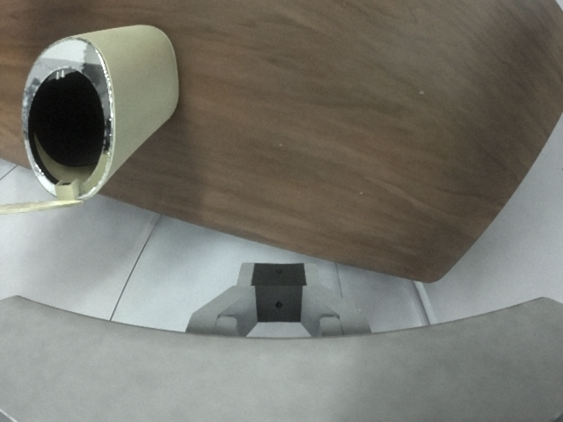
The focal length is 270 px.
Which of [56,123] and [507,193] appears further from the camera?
[507,193]

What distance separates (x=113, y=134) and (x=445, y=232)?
1.642 feet

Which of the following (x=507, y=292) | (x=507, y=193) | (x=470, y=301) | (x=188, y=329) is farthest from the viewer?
(x=470, y=301)

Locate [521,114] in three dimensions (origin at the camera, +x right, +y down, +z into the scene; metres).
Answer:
(0.372, -0.150, 0.281)

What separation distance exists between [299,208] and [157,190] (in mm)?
215

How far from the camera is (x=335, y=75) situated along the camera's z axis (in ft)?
0.911

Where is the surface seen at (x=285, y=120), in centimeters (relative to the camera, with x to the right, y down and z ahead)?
(0.5, -10.9, 31.3)

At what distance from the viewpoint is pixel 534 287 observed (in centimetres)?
28.8

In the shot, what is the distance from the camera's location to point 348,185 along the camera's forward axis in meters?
0.367

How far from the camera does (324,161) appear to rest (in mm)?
345

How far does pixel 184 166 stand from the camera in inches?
13.75

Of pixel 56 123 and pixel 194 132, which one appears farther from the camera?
pixel 194 132

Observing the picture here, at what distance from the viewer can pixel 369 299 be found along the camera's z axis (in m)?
0.529

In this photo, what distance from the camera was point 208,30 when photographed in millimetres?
245

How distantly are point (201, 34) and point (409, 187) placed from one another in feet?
1.130

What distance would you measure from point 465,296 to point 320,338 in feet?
1.760

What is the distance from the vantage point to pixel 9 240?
0.300 m
